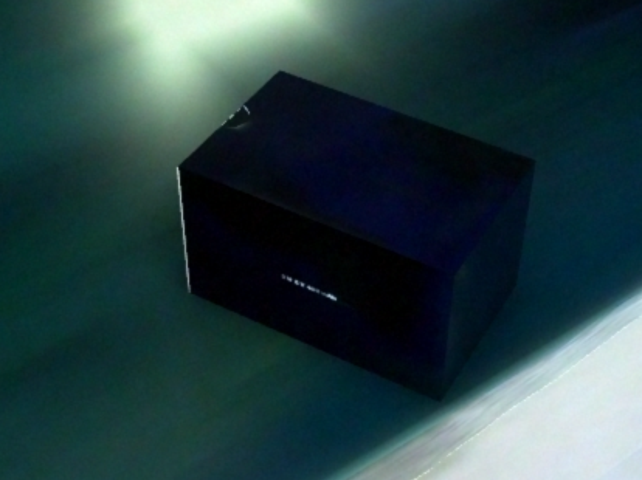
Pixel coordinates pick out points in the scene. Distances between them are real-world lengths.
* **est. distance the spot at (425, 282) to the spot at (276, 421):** 81 mm.
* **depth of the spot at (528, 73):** 619 mm.
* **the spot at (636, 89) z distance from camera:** 610 mm.
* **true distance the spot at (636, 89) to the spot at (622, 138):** 43 mm.
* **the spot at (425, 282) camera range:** 424 mm.
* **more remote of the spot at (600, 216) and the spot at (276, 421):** The spot at (600, 216).
